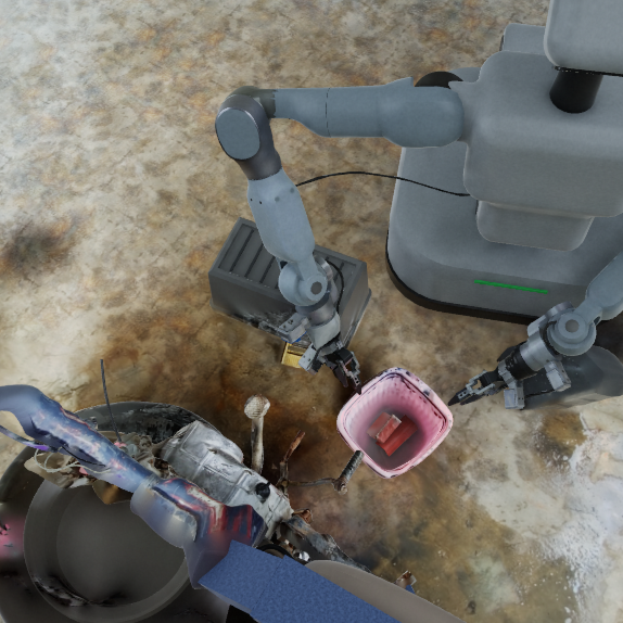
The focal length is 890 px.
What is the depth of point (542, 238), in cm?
170.6
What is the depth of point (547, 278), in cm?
192.2
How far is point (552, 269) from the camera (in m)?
1.92
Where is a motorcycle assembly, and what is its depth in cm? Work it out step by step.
Pixel: (175, 509)
Endpoints: (160, 536), (247, 467)
Size in pixels = √((247 − 160)² + (536 − 467)²) = 111 px
Actual size ≈ 20.5 cm
Distance from the camera = focal length × actual size ÷ size in pixels = 890 × 20.5 ÷ 111 = 164.4 cm
